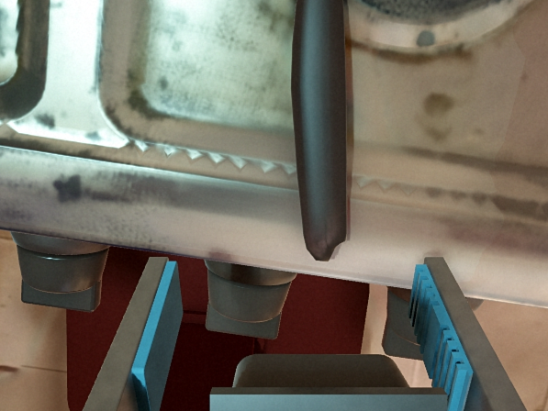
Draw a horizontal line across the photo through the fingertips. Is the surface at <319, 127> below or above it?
In the photo, the surface at <319, 127> is above the fingertips.
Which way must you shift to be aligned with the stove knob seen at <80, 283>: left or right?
Should be left.
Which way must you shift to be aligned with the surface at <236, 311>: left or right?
Should be left.
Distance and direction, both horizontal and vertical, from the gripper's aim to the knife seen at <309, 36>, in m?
Slide 0.01 m right and 0.07 m up.
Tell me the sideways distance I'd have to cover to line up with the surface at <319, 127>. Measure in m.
About 0.01 m right.
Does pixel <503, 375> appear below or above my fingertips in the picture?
Pixel <503, 375> appears below the fingertips in the picture.
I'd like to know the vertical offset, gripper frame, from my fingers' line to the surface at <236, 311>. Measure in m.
It's 0.06 m down.
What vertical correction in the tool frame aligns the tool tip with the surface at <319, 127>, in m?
The surface at <319, 127> is 0.04 m up.
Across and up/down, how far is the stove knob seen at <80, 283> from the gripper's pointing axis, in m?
The gripper should go 0.10 m left and 0.05 m down.
